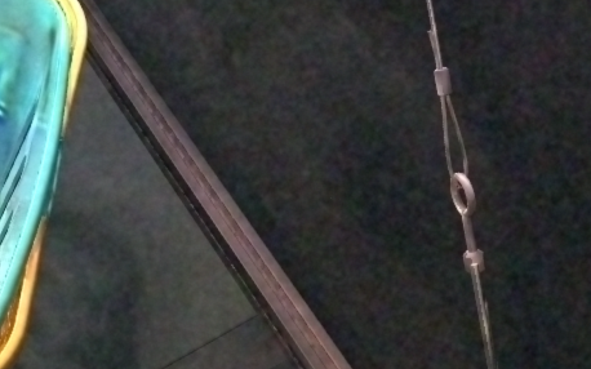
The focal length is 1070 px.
- What depth would a depth sensor at the camera report for pixel <187, 138>? Answer in inches. Return JSON.
- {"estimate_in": 25.4}
- Depth reading at pixel <417, 307>? Answer in inches. Return JSON.
- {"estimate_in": 20.3}
- How far does pixel <549, 262> lie from the point of view of this shot? Answer in inches. Return JSON.
- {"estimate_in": 16.9}
